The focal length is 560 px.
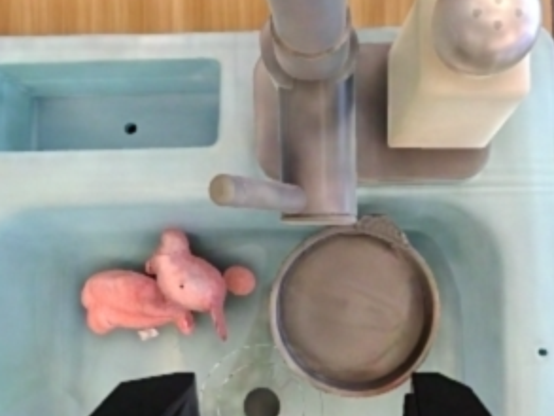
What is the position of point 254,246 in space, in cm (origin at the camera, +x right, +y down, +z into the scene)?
(-1.0, 1.9, 27.0)

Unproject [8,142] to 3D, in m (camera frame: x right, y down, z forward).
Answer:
(-0.113, -0.027, 0.251)

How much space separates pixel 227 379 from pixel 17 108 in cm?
15.4

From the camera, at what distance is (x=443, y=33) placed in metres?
0.134

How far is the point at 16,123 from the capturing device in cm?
25.7

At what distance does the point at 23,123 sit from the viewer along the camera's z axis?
26.3 centimetres

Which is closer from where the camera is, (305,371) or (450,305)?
(305,371)

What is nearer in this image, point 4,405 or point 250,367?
point 4,405

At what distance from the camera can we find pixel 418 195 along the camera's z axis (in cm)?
21.6

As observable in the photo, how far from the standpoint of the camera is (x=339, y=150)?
0.167 m

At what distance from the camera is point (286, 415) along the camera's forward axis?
266 millimetres

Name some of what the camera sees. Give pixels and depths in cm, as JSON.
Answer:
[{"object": "gray faucet knob", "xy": [269, 197], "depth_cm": 15.2}, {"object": "white salt shaker", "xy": [447, 70], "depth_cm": 14.6}, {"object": "pink plush toy", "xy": [127, 305], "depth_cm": 25.9}]

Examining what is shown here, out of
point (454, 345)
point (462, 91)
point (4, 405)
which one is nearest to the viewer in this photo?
point (462, 91)

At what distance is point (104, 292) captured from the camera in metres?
0.261

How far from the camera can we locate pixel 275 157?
0.208 metres

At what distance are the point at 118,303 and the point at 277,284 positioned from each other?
87mm

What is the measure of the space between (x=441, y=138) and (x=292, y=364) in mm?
100

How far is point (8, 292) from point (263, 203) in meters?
0.148
